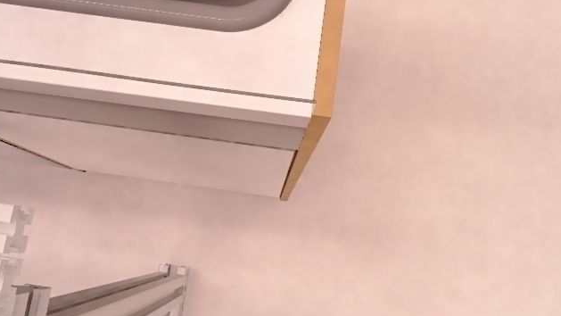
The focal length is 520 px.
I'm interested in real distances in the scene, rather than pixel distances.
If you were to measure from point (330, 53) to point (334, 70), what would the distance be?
1.0cm

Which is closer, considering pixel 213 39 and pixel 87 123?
pixel 213 39

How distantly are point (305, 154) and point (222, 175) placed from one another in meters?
0.213

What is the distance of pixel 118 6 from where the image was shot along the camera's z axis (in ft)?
0.898

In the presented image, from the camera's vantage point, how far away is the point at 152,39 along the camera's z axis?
279mm

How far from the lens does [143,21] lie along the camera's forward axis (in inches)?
11.03

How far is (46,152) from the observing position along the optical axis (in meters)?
0.595

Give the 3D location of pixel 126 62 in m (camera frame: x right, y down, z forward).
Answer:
(-0.084, -0.052, 0.276)

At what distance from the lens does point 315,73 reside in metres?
0.278

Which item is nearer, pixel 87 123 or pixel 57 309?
pixel 57 309

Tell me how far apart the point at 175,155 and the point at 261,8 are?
0.790 ft

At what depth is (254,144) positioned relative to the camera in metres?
0.385

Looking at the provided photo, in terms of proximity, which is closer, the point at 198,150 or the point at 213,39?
the point at 213,39

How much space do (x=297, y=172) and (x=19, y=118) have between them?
0.244 meters

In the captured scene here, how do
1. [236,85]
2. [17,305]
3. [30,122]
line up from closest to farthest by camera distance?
[17,305], [236,85], [30,122]

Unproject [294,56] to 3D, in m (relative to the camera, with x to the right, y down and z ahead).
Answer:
(0.008, -0.055, 0.280)

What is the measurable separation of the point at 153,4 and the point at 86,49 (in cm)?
4.4

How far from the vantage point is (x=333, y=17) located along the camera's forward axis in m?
0.284

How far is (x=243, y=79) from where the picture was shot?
0.277m

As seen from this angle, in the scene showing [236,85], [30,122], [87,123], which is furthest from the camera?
[30,122]

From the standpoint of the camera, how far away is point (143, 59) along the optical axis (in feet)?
0.908

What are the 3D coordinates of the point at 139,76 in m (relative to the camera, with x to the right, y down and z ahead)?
(-0.076, -0.044, 0.275)

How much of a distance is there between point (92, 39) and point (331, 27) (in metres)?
0.132
